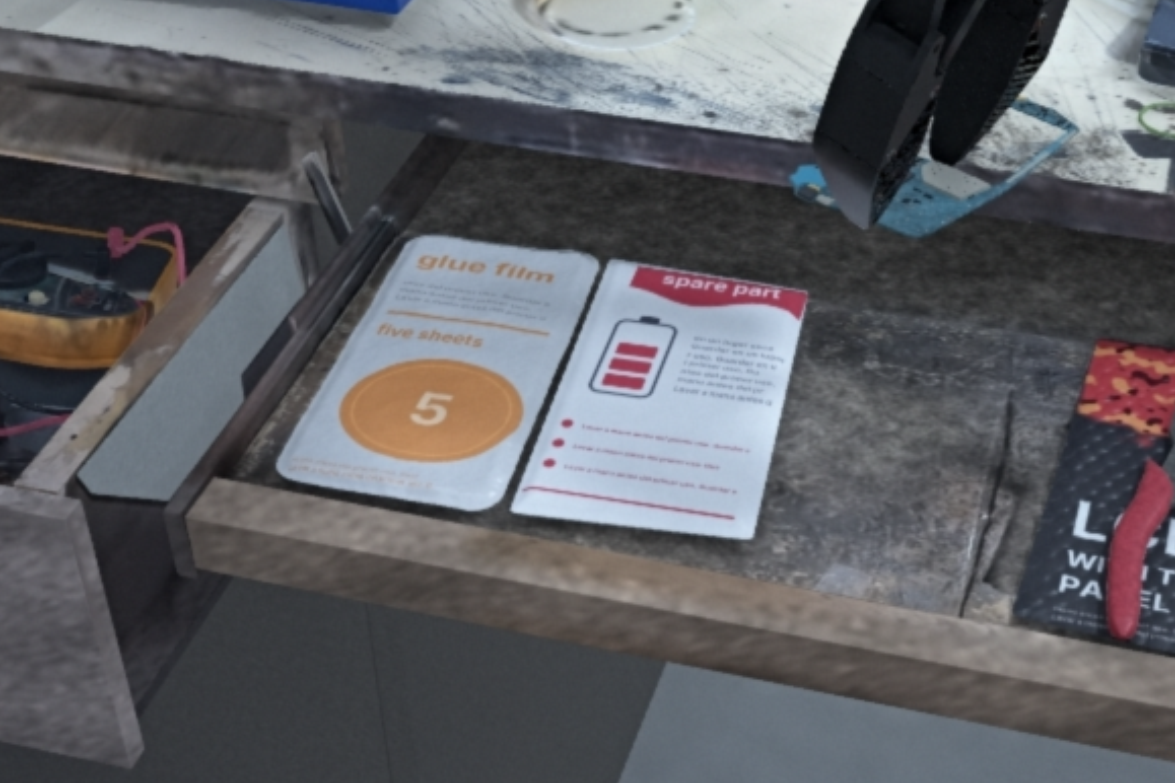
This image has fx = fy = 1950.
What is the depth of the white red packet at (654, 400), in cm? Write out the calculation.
Real size ≈ 9.1 cm
Edges: (562, 379), (777, 428)
Size in pixels = √((777 − 562)² + (428 − 379)²) = 221 px
Depth = focal length × real size / size in pixels = 1950 × 9.1 / 221 = 80.3 cm
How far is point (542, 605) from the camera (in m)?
0.702
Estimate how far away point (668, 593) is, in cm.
69.4
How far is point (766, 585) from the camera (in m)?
0.698
